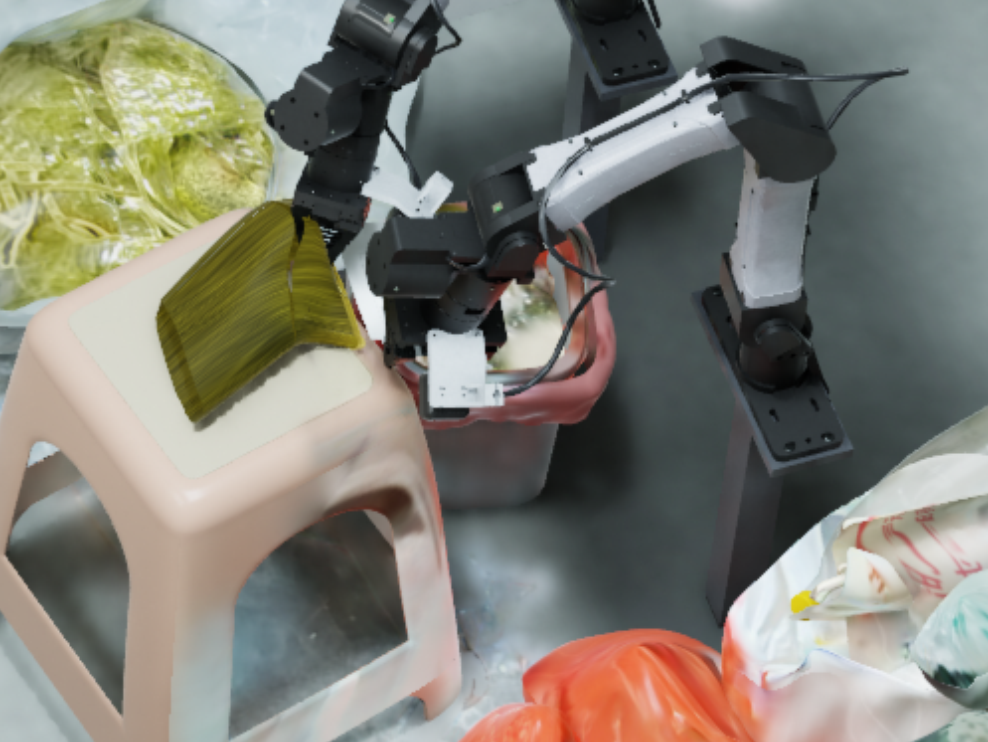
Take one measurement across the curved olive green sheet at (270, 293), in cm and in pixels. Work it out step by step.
True size ~ 16.8 cm
Edge pixels: (161, 343), (331, 266)
Size in pixels = sqrt((331 - 161)**2 + (343 - 266)**2) = 187 px
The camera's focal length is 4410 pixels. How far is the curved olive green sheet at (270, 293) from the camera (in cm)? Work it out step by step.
Distance from the camera = focal length * true size / size in pixels = 4410 * 16.8 / 187 = 396.2 cm
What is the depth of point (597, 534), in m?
4.452
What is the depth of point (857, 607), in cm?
402.8
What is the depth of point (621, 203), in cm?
472.7
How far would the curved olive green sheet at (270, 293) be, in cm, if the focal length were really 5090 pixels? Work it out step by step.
Distance from the camera = focal length * true size / size in pixels = 5090 * 16.8 / 187 = 457.3 cm
